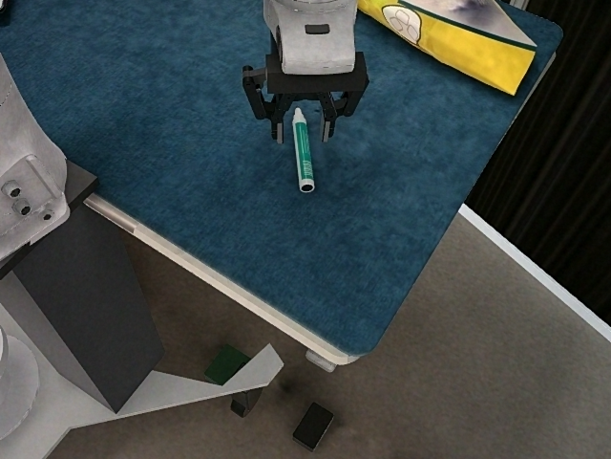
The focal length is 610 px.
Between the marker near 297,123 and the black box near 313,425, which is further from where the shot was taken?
The black box.
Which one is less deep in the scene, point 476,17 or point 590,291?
Point 476,17.
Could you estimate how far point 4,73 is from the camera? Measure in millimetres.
About 569 millimeters.
